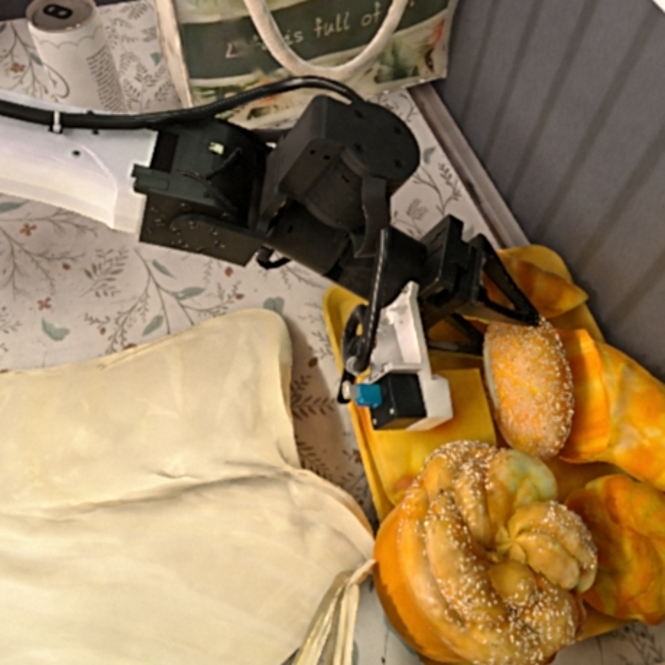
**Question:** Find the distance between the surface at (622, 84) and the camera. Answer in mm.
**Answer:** 445

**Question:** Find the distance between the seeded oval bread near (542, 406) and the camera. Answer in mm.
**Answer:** 452

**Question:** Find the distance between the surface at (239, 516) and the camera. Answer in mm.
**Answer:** 443

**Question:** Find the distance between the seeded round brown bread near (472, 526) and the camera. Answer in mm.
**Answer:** 384

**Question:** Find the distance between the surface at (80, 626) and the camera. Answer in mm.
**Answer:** 419

